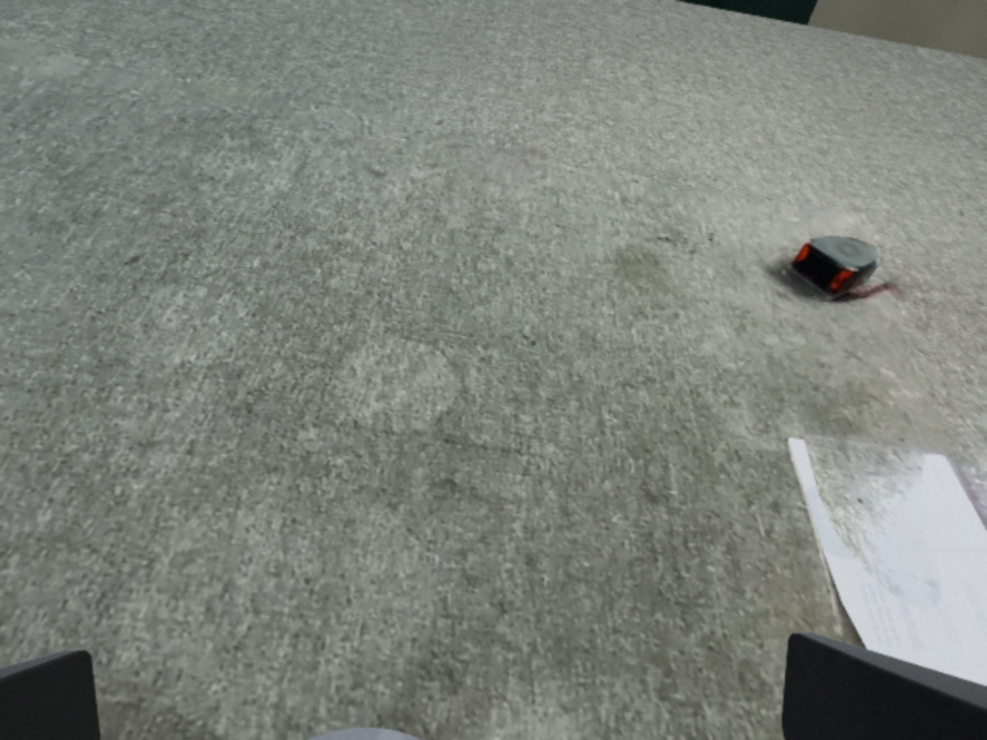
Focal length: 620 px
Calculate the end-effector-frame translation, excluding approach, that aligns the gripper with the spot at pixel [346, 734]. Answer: left 5.6 centimeters, down 14.5 centimeters
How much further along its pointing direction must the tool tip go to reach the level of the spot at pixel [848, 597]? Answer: roughly 29.3 centimeters
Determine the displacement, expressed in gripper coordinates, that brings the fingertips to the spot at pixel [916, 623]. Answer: right 27.6 centimeters, down 16.8 centimeters, forward 28.9 centimeters
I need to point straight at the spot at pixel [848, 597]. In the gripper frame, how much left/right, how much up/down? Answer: right 23.4 centimeters, down 15.2 centimeters
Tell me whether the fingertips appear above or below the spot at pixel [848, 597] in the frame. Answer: below
